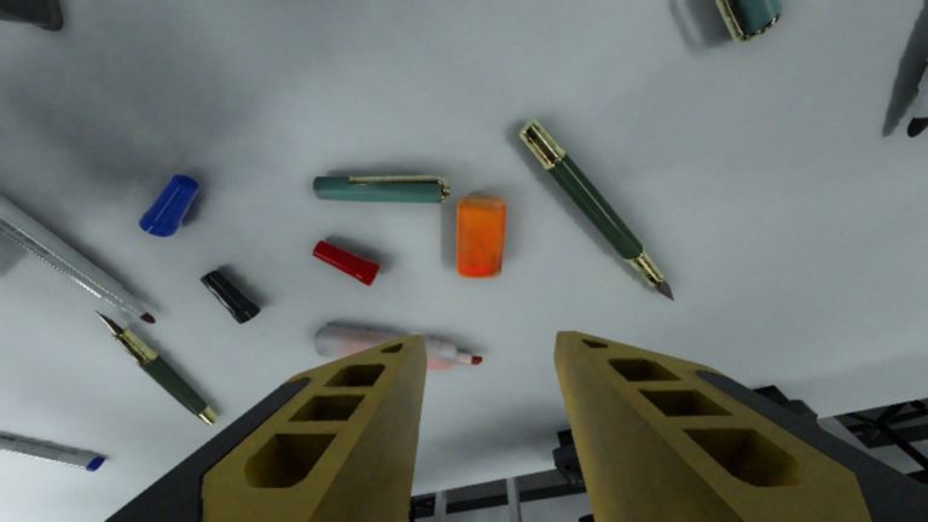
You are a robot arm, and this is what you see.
The orange highlighter cap @ (487, 212): how wide (cm)? Number only.
=> 2.4
Camera-to-teal fountain pen cap @ (347, 186) range (cm)? Number only.
=> 12.8
Tell me the distance from the viewpoint to the black marker cap @ (219, 286). Use cm. Number only.
=> 16.4
Find the depth of the dark green fountain pen @ (626, 244). Use cm. Number only.
=> 14.1
